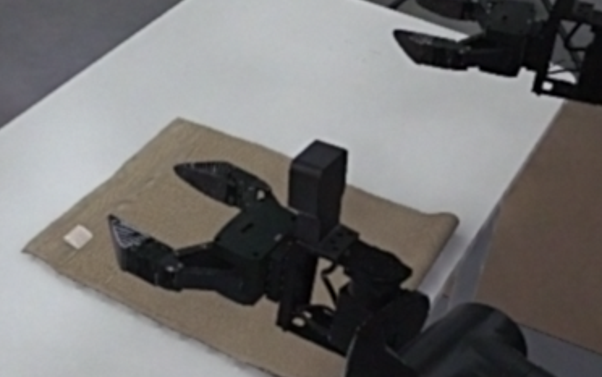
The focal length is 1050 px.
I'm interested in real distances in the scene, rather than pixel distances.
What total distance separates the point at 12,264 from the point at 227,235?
1.268 feet

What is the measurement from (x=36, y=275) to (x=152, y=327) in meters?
0.150

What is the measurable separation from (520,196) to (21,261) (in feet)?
5.718

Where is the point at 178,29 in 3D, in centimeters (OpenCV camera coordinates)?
(-18.5, -24.0, 159.3)

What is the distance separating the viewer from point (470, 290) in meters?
1.815

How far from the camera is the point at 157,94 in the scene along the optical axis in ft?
4.758

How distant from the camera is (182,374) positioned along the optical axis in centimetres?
105.8

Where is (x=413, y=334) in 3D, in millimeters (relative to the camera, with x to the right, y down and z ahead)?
(93, 121, 866)

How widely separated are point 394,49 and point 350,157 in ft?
0.980

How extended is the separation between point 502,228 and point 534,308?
0.897ft

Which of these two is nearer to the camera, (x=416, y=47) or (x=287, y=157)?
(x=416, y=47)

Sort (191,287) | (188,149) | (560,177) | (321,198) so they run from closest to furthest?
(321,198) < (191,287) < (188,149) < (560,177)

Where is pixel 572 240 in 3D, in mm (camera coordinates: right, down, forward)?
(656, 126, 2553)

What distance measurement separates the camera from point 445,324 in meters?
0.814

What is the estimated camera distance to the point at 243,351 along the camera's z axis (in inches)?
42.59

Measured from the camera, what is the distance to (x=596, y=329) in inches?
91.16

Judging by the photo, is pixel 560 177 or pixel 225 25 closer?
pixel 225 25

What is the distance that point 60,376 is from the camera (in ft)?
3.408

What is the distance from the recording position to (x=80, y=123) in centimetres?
137.8

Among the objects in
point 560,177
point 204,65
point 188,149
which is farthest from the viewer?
point 560,177

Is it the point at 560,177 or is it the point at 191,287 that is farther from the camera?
the point at 560,177

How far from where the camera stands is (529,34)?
1181mm

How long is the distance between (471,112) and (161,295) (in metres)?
0.581
